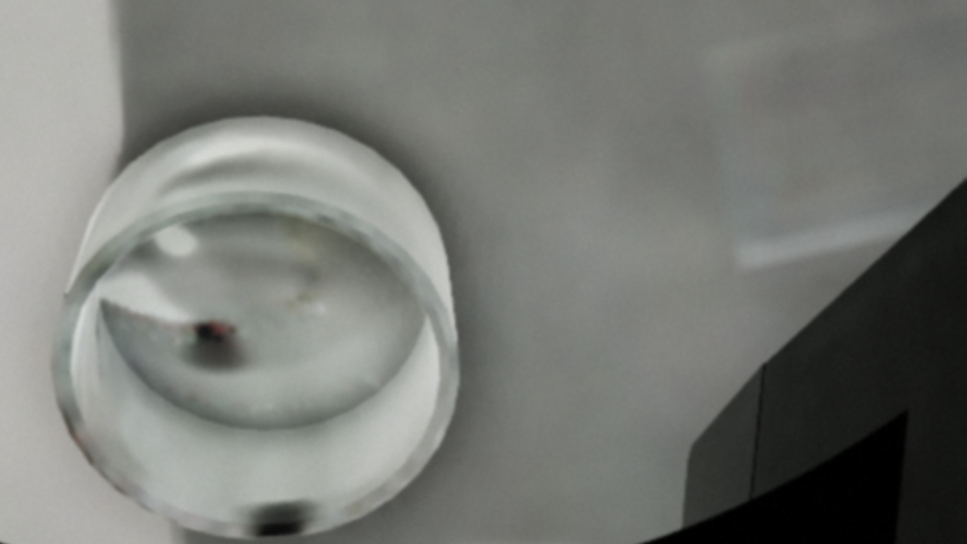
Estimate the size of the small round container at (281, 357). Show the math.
Physical size ≈ 3.4 cm
Edges: (254, 117), (254, 539)
Size in the image = 539 - 117 = 422 px
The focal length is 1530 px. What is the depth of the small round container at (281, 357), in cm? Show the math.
Distance from the camera = focal length × physical size / size in the image = 1530 × 3.4 / 422 = 12.3 cm
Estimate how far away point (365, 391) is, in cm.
13.2
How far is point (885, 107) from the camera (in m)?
0.123
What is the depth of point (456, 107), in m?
0.124
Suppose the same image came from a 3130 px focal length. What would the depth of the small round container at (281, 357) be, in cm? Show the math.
Distance from the camera = focal length × physical size / size in the image = 3130 × 3.4 / 422 = 25.2 cm
